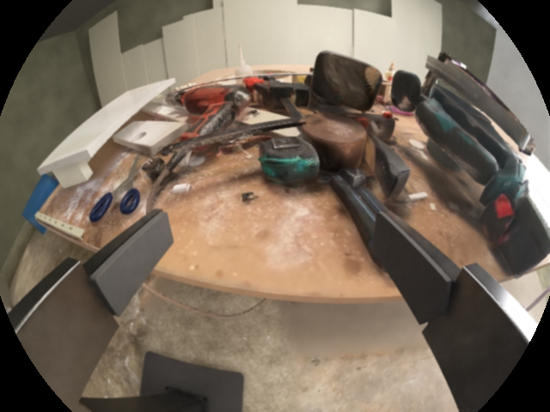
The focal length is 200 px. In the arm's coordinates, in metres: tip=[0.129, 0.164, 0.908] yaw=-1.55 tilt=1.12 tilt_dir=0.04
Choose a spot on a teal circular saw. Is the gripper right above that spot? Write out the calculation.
Teal circular saw: at (486, 162)
Going straight down, the gripper lands at: (282, 344)
Offset right in the image ≈ 0.249 m
Offset up in the image ≈ 0.087 m
Image right, in the arm's axes = (cos(yaw), sin(yaw)) = (cos(-1.55), sin(-1.55)) = (0.021, -1.000)
Image up, in the arm's axes = (-sin(yaw), cos(yaw)) = (1.000, 0.021)
Move = offset right * image right + offset up * image up = 0.249 * (0.021, -1.000) + 0.087 * (1.000, 0.021) = (0.092, -0.247) m
New position = tip + move = (0.129, 0.164) + (0.092, -0.247) = (0.221, -0.083) m
Length of the move = sqrt(0.092^2 + (-0.247)^2) = 0.264 m
Lined up (within 0.02 m)? 0.264 >= 0.02, so no
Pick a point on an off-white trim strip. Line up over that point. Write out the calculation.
Off-white trim strip: at (68, 227)
Going straight down, the gripper lands at: (282, 344)
Offset right in the image ≈ -0.311 m
Offset up in the image ≈ 0.053 m
Image right, in the arm's axes = (cos(yaw), sin(yaw)) = (cos(-1.55), sin(-1.55)) = (0.021, -1.000)
Image up, in the arm's axes = (-sin(yaw), cos(yaw)) = (1.000, 0.021)
Move = offset right * image right + offset up * image up = -0.311 * (0.021, -1.000) + 0.053 * (1.000, 0.021) = (0.046, 0.312) m
New position = tip + move = (0.129, 0.164) + (0.046, 0.312) = (0.175, 0.476) m
Length of the move = sqrt(0.046^2 + 0.312^2) = 0.315 m
Lined up before moving (within 0.02 m)? 0.315 >= 0.02, so no
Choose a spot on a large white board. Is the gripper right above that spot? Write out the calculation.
Large white board: at (72, 160)
Going straight down, the gripper lands at: (282, 344)
Offset right in the image ≈ -0.349 m
Offset up in the image ≈ 0.155 m
Image right, in the arm's axes = (cos(yaw), sin(yaw)) = (cos(-1.55), sin(-1.55)) = (0.021, -1.000)
Image up, in the arm's axes = (-sin(yaw), cos(yaw)) = (1.000, 0.021)
Move = offset right * image right + offset up * image up = -0.349 * (0.021, -1.000) + 0.155 * (1.000, 0.021) = (0.148, 0.352) m
New position = tip + move = (0.129, 0.164) + (0.148, 0.352) = (0.277, 0.516) m
Length of the move = sqrt(0.148^2 + 0.352^2) = 0.382 m
Lined up (within 0.02 m)? 0.382 >= 0.02, so no
